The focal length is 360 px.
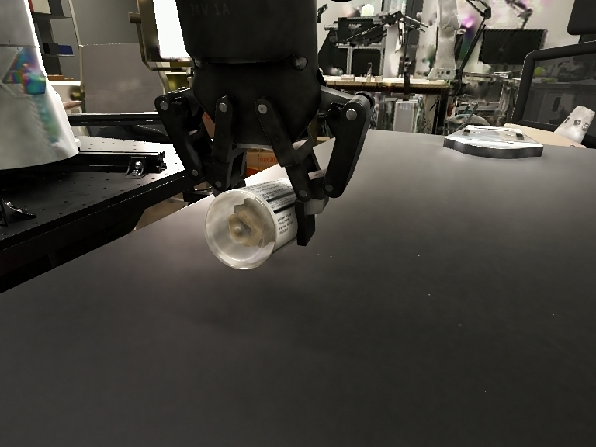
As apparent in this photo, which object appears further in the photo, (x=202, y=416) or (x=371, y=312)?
(x=371, y=312)

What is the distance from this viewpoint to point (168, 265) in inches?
12.88

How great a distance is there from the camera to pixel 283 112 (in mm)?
208

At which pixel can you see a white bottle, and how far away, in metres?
(264, 225), 0.211 metres

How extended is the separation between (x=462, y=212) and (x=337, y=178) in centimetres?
29.8

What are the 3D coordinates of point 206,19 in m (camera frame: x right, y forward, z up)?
(-0.043, 0.169, 0.096)

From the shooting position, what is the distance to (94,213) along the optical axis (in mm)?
445

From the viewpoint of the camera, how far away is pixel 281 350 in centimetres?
23.3

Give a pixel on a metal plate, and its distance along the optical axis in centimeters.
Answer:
(489, 143), 73.3 centimeters

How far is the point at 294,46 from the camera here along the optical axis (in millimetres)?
180

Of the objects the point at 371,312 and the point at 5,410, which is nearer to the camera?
the point at 5,410

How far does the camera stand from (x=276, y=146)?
213 mm

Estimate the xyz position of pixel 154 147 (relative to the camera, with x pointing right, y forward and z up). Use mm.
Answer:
(-300, 755, 160)

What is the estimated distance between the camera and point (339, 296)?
287 millimetres

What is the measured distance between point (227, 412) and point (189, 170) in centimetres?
15.6

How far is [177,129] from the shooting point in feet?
0.782

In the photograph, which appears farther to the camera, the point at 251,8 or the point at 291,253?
the point at 291,253

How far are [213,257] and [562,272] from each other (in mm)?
319

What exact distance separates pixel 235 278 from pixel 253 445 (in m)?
0.149
